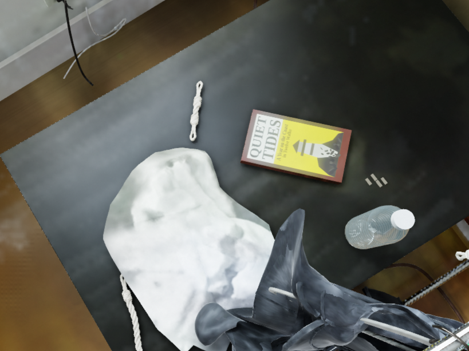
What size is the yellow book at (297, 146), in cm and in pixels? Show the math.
Physical size ≈ 19.0 cm
Endpoints: (246, 136), (346, 157)
Size in the image = sqrt((346 - 246)^2 + (157 - 136)^2) = 102 px
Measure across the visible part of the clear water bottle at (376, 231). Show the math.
Physical size ≈ 5.9 cm
Endpoints: (368, 211), (382, 245)
Size in the image = sqrt((382 - 368)^2 + (245 - 211)^2) = 37 px
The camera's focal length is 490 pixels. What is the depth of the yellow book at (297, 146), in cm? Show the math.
Distance = focal length * physical size / size in the image = 490 * 19.0 / 102 = 91.3 cm
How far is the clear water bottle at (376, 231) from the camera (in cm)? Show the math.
Distance = focal length * physical size / size in the image = 490 * 5.9 / 37 = 78.1 cm
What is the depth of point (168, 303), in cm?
86.5
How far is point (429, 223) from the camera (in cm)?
90.5
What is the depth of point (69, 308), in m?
1.344
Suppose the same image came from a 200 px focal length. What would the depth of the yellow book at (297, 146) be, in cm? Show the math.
Distance = focal length * physical size / size in the image = 200 * 19.0 / 102 = 37.3 cm
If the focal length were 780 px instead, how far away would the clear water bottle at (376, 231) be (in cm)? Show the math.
Distance = focal length * physical size / size in the image = 780 * 5.9 / 37 = 124.4 cm
